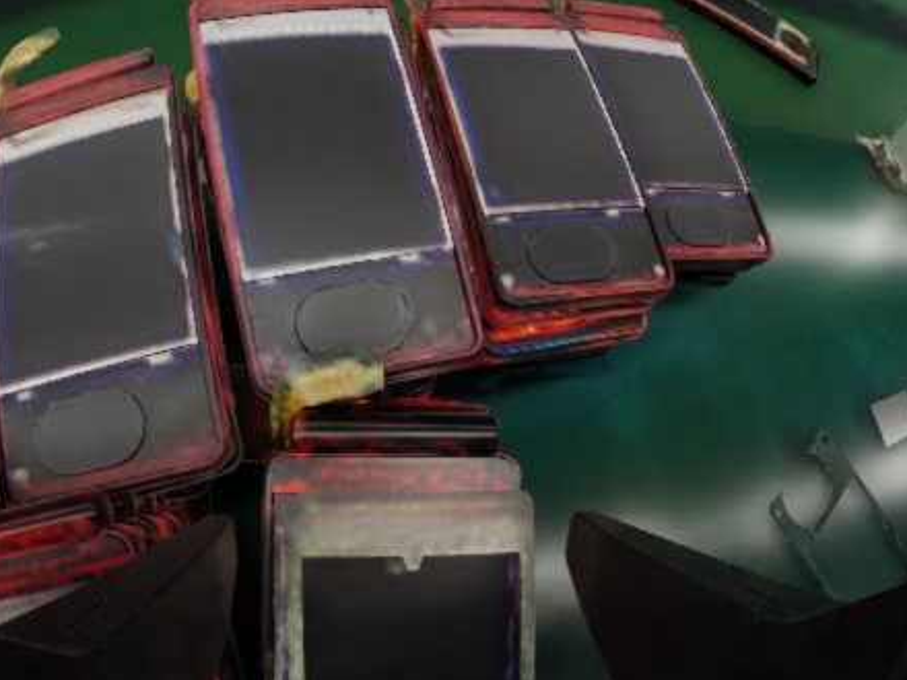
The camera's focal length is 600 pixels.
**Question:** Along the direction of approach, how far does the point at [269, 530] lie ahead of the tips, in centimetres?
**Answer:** The point at [269, 530] is 1.0 cm ahead.

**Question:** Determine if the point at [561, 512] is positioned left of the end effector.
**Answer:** No.

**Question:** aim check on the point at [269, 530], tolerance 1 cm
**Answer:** No.

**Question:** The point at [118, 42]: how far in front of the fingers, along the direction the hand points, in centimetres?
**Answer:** 20.4 cm along the approach axis.

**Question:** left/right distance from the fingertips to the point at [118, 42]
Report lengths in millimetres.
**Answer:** Best guess: 126 mm to the left.

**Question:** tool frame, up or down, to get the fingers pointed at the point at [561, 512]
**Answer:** It's down in the gripper's frame.

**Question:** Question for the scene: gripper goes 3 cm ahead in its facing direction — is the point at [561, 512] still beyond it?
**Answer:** Yes.

